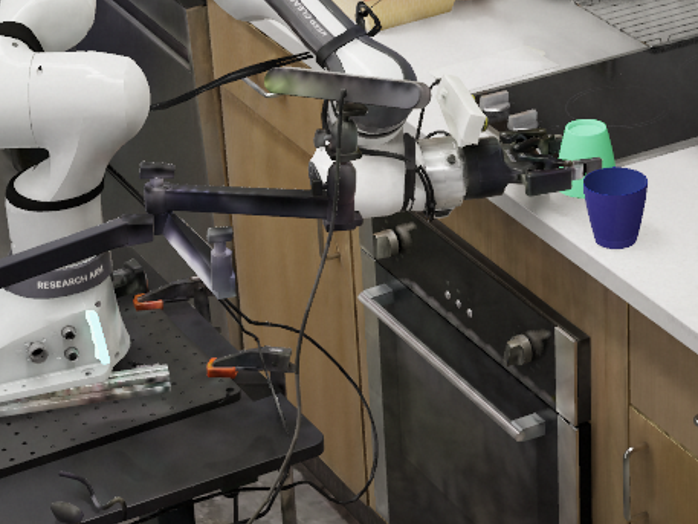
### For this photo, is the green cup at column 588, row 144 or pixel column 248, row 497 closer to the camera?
green cup at column 588, row 144

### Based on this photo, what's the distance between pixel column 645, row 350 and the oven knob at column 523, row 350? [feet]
0.8

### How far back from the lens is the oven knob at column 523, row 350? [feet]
10.1

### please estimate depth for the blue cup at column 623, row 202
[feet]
9.4

